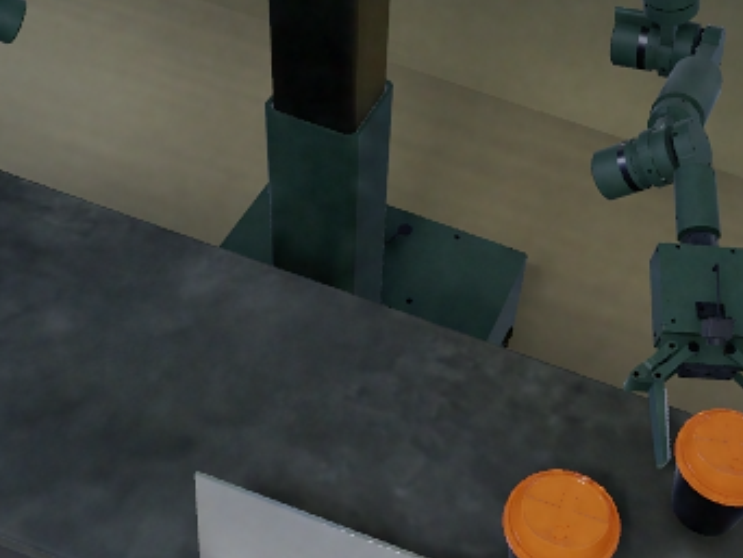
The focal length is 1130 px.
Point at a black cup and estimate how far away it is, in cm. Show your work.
Location: (724, 517)
Endpoints: (673, 490), (736, 524)
Span in pixels = sqrt((736 - 673)**2 + (524 - 490)**2) = 72 px
Physical span ~ 6.0 cm
Distance from the camera = focal length * physical span / span in pixels = 1130 * 6.0 / 72 = 94.2 cm
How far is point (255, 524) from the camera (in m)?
0.82
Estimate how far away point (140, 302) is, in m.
1.08
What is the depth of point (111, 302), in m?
1.07
